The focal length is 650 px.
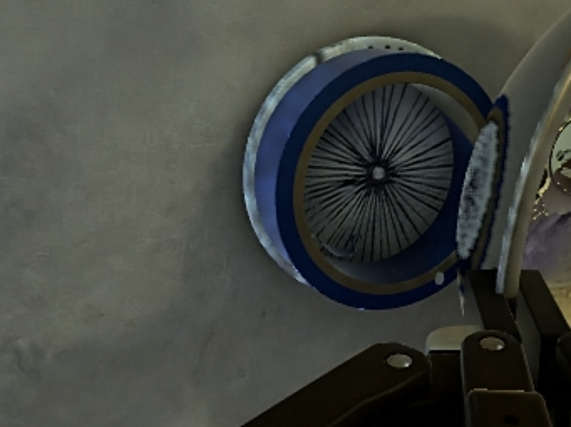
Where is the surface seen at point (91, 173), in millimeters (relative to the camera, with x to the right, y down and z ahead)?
(-64, -13, 229)

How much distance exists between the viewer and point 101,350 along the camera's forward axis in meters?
0.25

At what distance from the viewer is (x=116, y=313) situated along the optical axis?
0.25 meters

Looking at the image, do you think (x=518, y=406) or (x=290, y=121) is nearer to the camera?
(x=518, y=406)

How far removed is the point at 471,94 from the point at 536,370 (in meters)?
0.13

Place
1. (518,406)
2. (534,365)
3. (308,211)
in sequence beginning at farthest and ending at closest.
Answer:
(308,211) → (534,365) → (518,406)

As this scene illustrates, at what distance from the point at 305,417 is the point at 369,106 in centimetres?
16.3

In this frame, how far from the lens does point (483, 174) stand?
17.0 cm

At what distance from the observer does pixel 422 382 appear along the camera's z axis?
113 millimetres

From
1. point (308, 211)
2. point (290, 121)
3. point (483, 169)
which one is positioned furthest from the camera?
point (308, 211)

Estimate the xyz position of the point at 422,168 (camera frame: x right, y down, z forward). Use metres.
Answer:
(0.056, -0.018, 0.261)

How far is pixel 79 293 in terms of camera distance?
240 millimetres

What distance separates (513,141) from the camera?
158 mm

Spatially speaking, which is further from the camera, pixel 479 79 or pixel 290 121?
pixel 479 79

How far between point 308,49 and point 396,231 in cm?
8.1

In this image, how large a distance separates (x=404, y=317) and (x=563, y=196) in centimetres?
9.0

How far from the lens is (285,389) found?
27.8 centimetres

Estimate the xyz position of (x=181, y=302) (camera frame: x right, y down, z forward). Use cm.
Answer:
(-3.8, 3.3, 25.2)

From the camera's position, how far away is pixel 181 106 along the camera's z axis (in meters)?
0.23

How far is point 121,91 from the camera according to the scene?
0.738ft

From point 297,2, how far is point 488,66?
0.09 metres

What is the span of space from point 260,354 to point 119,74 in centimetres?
12.0
